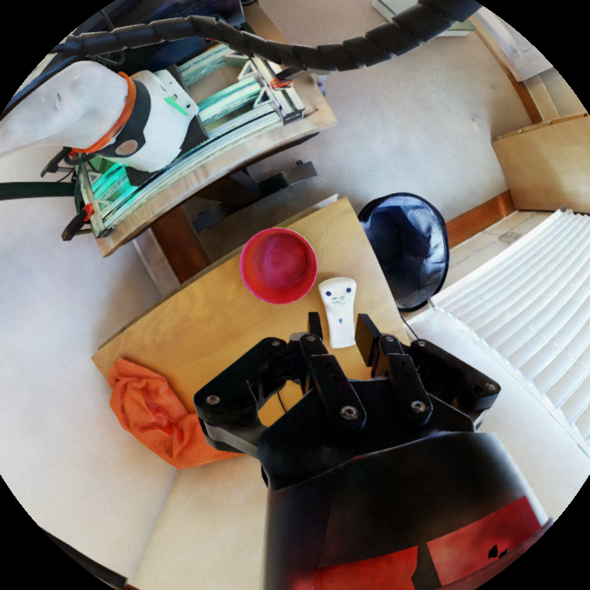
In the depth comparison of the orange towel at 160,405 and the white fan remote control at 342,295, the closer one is the white fan remote control.
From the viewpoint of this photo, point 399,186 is forty-one inches away.
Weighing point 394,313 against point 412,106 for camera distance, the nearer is point 394,313.
